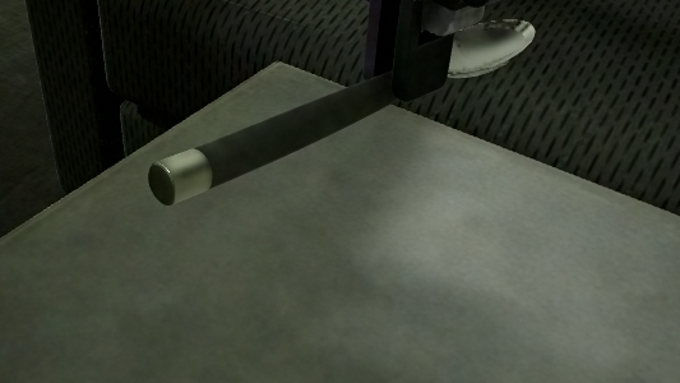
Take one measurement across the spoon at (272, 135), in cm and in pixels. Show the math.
Real span ≈ 1.3 cm
Endpoints: (266, 119), (281, 157)
Span in the image = √((281 − 266)² + (157 − 119)²) = 41 px
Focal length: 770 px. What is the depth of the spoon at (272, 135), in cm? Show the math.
Depth = focal length × real span ÷ span in the image = 770 × 1.3 ÷ 41 = 24.4 cm
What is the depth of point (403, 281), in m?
0.450
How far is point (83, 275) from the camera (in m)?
0.441
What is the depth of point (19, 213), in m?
1.156
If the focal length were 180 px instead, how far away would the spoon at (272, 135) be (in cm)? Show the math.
Depth = focal length × real span ÷ span in the image = 180 × 1.3 ÷ 41 = 5.7 cm
